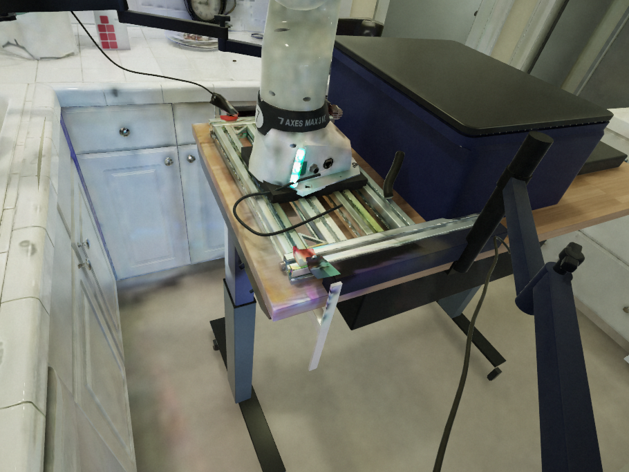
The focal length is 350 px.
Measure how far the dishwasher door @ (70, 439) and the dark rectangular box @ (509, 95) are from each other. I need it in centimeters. 93.6
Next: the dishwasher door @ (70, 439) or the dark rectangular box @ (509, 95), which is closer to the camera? dishwasher door
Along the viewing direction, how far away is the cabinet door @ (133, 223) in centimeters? 136.4
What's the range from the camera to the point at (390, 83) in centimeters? 68.5
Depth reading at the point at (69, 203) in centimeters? 91.3
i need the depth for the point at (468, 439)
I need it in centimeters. 133.7
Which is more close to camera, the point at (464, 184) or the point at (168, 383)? point at (464, 184)
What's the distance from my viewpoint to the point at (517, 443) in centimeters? 135.2
